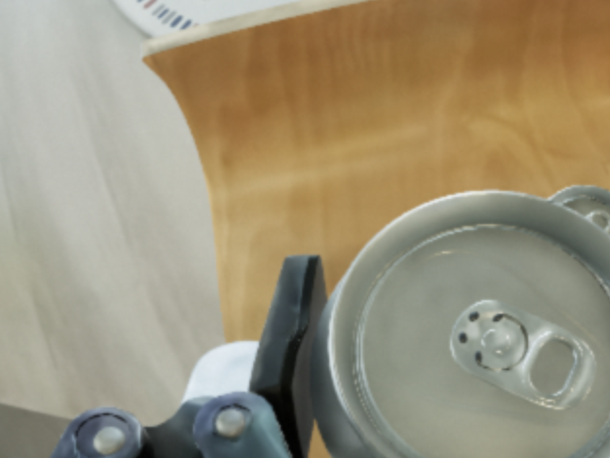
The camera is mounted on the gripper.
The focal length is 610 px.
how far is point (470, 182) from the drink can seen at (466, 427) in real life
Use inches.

14.2 inches

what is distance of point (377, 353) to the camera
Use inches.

3.8 inches

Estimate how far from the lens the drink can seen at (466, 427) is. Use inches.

3.4 inches

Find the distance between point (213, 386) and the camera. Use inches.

4.0 inches

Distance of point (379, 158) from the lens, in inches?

17.1 inches

